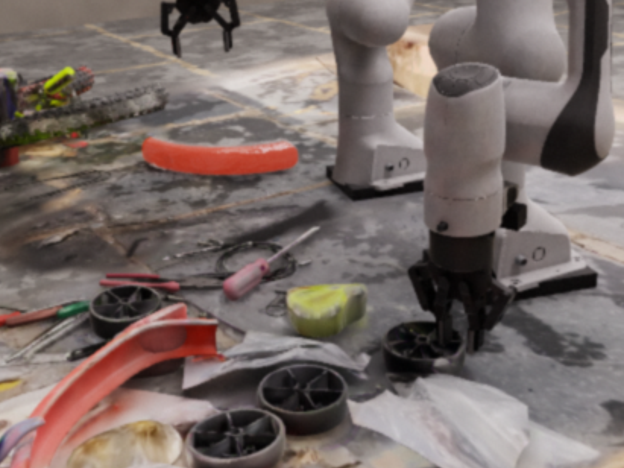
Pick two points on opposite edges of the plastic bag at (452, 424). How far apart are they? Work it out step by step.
True size ≈ 15.6 cm
Edges: (380, 395), (520, 451)
Size in the image = √((520 - 380)² + (451 - 395)²) = 151 px
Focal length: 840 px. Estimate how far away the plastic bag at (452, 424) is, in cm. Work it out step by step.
Depth = focal length × true size / size in the image = 840 × 15.6 / 151 = 86.8 cm
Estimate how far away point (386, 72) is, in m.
1.65
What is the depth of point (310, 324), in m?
1.16
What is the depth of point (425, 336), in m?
1.09
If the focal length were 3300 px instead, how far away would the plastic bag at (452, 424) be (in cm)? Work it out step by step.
Depth = focal length × true size / size in the image = 3300 × 15.6 / 151 = 340.9 cm
